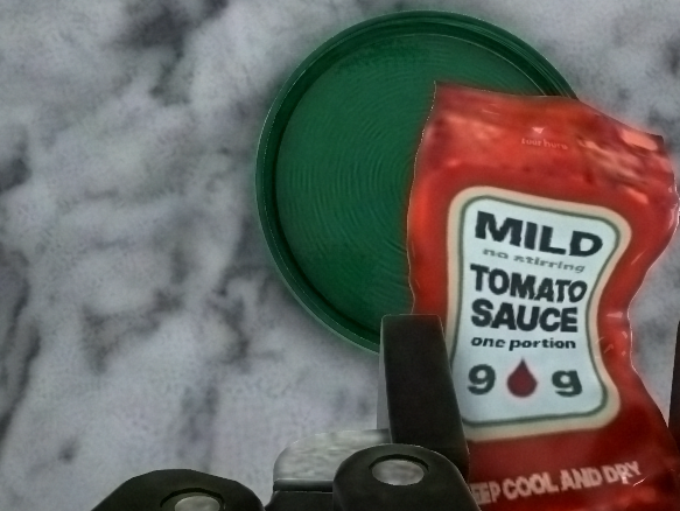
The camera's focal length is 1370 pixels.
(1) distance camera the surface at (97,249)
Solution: Roughly 32.6 centimetres
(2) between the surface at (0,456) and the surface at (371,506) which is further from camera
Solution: The surface at (0,456)
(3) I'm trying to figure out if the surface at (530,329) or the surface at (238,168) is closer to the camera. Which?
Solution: The surface at (530,329)
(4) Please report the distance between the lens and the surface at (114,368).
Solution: Roughly 32.3 centimetres
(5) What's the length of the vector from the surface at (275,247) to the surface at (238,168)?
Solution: Roughly 2.3 centimetres
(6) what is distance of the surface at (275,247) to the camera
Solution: Roughly 32.5 centimetres
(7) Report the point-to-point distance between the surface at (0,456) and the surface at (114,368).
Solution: Roughly 3.3 centimetres
